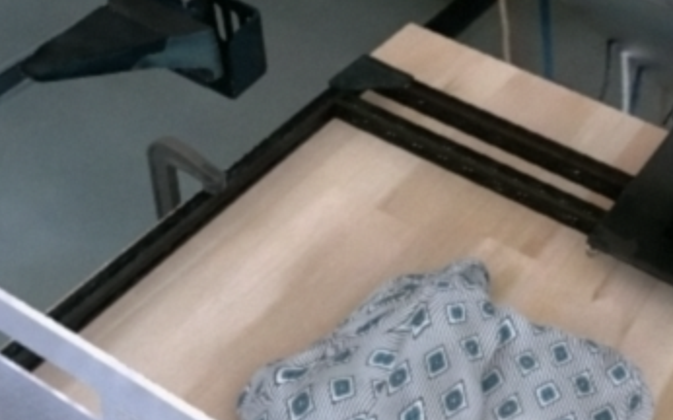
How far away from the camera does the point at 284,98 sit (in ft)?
7.558

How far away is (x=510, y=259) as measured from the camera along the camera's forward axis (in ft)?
2.564

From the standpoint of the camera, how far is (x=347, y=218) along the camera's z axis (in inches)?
32.05

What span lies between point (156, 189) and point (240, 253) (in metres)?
0.119

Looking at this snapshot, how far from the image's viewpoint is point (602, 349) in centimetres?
64.9

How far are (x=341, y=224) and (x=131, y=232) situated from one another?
1236 millimetres

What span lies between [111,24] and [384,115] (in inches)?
20.06

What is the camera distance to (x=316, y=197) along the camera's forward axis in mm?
833

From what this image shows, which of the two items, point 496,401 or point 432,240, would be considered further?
point 432,240

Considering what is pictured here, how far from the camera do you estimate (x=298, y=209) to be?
82.2 centimetres

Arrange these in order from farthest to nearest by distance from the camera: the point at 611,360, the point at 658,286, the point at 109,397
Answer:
the point at 658,286, the point at 611,360, the point at 109,397

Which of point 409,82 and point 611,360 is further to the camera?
point 409,82

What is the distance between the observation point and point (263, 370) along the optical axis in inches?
25.71

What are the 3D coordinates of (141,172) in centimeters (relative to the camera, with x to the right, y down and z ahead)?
(-41.4, -7.9, 210.6)

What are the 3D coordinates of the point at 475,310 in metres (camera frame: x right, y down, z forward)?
(0.093, 0.067, 0.635)

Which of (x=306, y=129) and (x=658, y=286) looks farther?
(x=306, y=129)

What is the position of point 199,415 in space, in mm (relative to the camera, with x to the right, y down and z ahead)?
(-58, 87, 412)

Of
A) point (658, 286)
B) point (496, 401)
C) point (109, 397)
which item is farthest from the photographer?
point (658, 286)

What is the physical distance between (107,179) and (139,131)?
16.9cm

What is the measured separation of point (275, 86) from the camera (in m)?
2.336

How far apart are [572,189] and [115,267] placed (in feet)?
1.297

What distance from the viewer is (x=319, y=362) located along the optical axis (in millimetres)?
624

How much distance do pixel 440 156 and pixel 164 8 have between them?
47.2 centimetres
